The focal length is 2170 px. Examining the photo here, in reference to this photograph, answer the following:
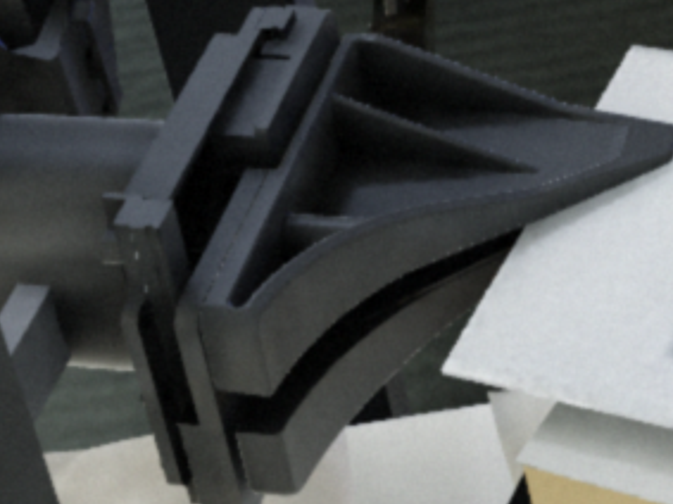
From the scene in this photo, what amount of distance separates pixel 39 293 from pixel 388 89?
3.77 inches

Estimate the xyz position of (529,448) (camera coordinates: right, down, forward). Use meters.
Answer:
(0.039, 0.040, 0.439)

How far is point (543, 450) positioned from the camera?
43.8 centimetres

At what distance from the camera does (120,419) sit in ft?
5.72

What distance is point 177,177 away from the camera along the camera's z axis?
1.489ft

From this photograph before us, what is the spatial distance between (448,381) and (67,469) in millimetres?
1141

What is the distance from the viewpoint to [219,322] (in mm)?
436

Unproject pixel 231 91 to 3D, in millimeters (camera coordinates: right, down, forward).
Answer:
(-23, -35, 478)

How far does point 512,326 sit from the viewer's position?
0.46 meters

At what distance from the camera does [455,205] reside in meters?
0.47

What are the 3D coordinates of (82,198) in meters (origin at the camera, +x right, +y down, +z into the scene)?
(-0.055, -0.012, 0.474)

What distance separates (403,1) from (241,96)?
0.40 m

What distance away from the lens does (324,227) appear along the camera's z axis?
461 mm

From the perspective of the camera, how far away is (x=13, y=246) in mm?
477

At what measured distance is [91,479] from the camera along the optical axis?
0.57 meters
